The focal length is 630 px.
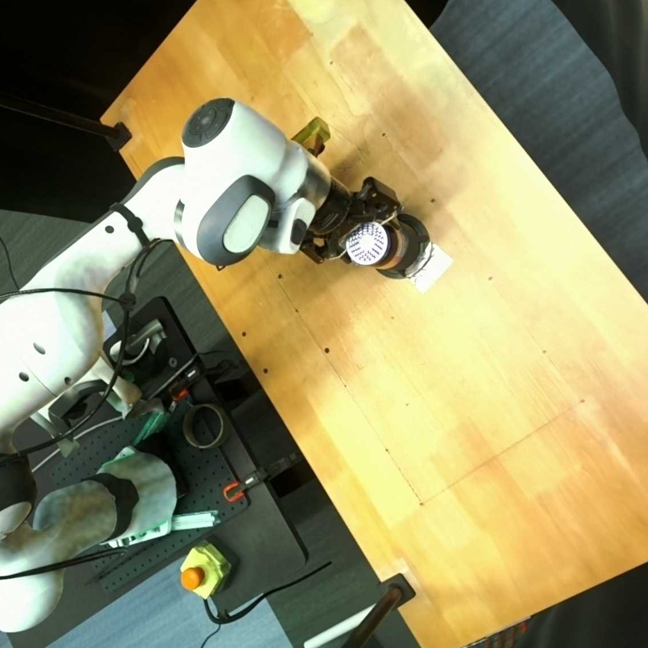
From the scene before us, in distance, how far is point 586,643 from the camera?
105.0cm

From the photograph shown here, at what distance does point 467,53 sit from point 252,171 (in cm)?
135.0

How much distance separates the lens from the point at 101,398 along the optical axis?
27.01 inches

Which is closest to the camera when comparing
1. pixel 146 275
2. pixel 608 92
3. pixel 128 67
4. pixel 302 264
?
pixel 302 264

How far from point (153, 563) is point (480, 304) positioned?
86.0 cm

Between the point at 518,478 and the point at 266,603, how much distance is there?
1548 millimetres

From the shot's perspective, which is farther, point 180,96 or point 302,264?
point 180,96

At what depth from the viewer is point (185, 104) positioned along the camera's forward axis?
1.205 m

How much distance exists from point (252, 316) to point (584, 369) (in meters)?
0.570

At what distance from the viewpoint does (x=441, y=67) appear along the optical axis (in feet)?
3.219

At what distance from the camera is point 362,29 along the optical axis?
1036 mm

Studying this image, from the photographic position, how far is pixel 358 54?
104.1cm

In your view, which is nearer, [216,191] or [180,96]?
[216,191]

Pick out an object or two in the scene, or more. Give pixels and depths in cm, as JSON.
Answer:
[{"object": "stop button", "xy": [206, 559], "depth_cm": 118.2}, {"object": "tape roll", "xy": [223, 435], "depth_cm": 120.0}, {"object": "black taped holder", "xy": [422, 252], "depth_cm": 100.4}]

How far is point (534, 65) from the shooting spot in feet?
5.679

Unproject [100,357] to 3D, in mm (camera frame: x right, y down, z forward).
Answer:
(-398, 59, 1125)

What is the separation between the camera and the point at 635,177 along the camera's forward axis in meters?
1.635

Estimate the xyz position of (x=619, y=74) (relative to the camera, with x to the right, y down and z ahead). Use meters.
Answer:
(0.620, -0.522, 1.332)
